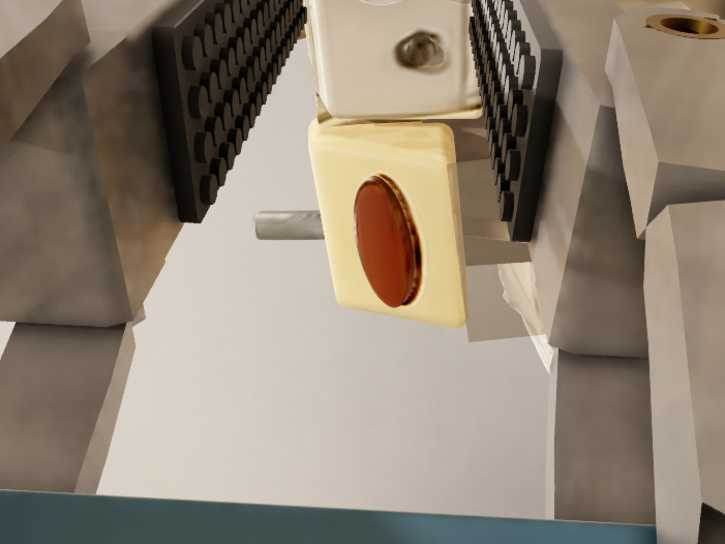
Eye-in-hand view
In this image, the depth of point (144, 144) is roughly 62 millimetres.
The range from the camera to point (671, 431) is 20 millimetres.
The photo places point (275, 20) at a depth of 104 millimetres.
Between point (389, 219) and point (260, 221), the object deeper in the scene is point (260, 221).
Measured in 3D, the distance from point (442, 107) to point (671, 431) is 160 millimetres.
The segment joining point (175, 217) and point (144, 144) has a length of 11 millimetres.
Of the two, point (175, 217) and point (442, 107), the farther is point (442, 107).
